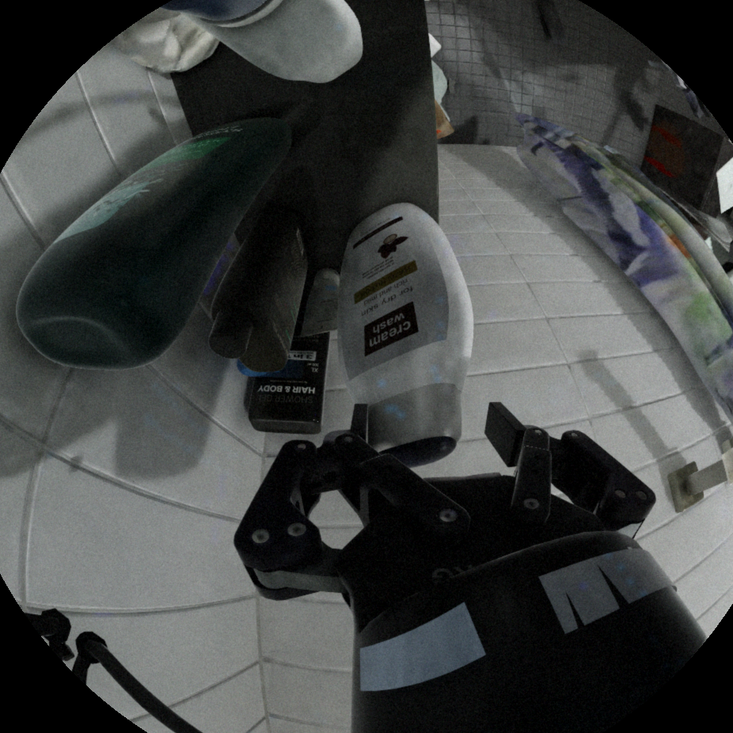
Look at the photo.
real distance the white lotion bottle seen at (407,264) to the dark bottle seen at (277,241) (centimetres): 10.4
distance from camera to the white lotion bottle seen at (407,264) (centimetres): 19.7
sensor-to-dark bottle seen at (277,241) distance (centimetres): 21.1
the spot at pixel (674,509) depth (centimetres): 16.4
